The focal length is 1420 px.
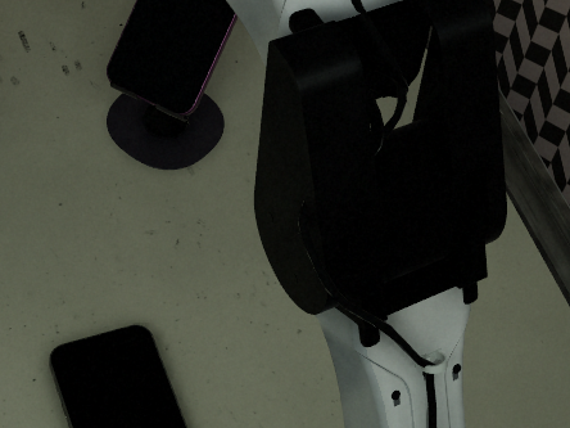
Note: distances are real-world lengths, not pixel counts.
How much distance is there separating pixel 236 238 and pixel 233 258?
0.018 m

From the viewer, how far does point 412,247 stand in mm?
587

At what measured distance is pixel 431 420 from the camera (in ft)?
2.059

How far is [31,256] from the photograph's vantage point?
990 mm

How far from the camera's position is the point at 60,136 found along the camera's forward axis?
105.1 cm

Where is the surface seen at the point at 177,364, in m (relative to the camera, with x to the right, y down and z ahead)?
(-0.072, 0.101, 0.958)

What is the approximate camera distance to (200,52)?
0.995m

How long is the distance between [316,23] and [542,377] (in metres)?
0.506

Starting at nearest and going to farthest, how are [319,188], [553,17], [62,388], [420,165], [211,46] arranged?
[319,188] < [420,165] < [62,388] < [211,46] < [553,17]

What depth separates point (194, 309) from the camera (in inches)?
38.72

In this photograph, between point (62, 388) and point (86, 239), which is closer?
point (62, 388)

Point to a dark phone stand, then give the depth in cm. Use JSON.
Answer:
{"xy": [186, 140], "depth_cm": 106.2}

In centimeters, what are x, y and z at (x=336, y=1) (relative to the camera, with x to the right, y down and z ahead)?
(2.1, -8.4, 56.1)

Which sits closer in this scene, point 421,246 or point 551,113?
point 421,246

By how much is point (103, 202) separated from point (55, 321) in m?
0.103

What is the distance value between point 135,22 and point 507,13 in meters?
0.327

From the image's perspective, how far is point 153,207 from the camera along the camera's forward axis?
1.026 metres

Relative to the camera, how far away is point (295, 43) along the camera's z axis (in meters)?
0.539
